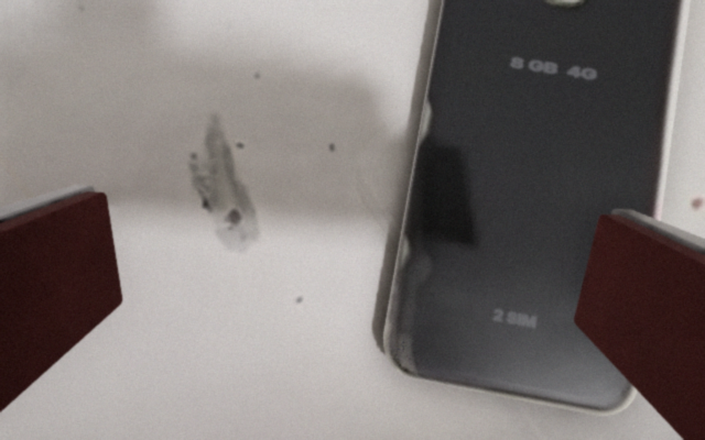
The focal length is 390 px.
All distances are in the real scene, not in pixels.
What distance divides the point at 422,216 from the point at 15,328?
0.091 meters

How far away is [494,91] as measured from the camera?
0.379ft

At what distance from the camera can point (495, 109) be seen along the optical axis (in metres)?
0.115

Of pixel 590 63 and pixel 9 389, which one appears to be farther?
pixel 590 63

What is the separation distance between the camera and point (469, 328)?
0.111 m

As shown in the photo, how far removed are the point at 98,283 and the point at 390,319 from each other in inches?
2.87

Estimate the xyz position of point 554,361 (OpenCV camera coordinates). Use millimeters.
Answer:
(56, 39, 110)

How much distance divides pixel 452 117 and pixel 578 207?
0.044m

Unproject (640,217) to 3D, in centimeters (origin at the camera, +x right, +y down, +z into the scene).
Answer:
(5.0, 0.0, 6.9)

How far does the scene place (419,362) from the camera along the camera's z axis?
0.111 metres

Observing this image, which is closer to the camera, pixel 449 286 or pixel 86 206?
pixel 86 206

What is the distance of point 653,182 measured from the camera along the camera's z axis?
0.112 meters

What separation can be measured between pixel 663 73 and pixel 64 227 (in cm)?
15.1

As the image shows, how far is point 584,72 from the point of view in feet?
0.377

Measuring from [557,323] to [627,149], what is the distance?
0.054 metres

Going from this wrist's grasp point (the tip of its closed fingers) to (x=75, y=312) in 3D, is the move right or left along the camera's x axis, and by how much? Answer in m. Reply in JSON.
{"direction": "left", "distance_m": 0.046}

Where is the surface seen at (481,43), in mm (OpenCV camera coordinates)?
(38, -52, 117)

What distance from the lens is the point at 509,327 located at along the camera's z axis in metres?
0.111

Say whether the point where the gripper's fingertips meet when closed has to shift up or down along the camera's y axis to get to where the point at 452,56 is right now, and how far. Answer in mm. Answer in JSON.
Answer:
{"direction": "up", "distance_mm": 56}

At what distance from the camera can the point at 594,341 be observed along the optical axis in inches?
2.88

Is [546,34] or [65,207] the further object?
[546,34]

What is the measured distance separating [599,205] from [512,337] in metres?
0.045

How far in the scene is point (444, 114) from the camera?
116 millimetres

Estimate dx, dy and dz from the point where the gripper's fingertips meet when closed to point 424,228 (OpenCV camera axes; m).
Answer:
(0.021, -0.005, 0.037)

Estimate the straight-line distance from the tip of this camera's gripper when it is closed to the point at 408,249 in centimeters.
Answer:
4.1
